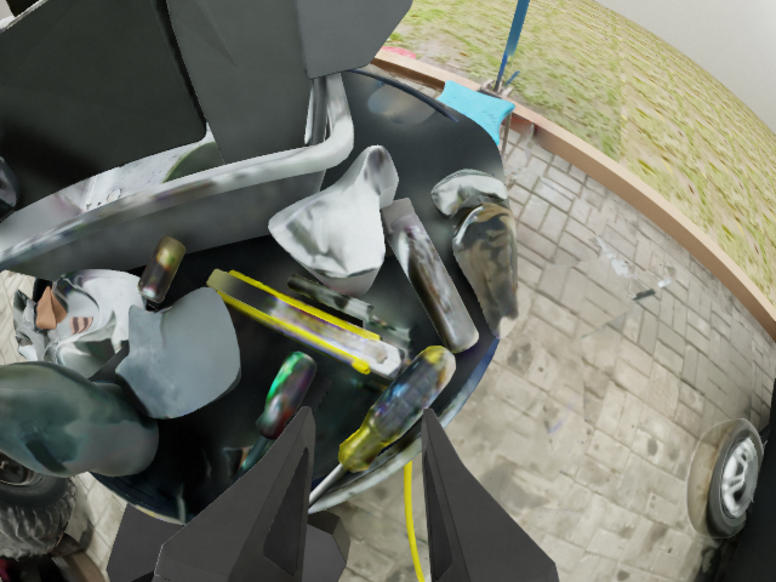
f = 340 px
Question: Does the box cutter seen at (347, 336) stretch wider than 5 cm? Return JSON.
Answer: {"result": false}

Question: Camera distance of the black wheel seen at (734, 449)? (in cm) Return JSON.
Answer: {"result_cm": 80.4}

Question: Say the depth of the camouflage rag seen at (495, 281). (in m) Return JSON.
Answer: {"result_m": 0.263}

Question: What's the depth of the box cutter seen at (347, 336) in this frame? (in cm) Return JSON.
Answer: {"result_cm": 22.1}

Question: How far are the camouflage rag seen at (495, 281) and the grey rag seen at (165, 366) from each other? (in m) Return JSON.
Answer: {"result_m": 0.248}

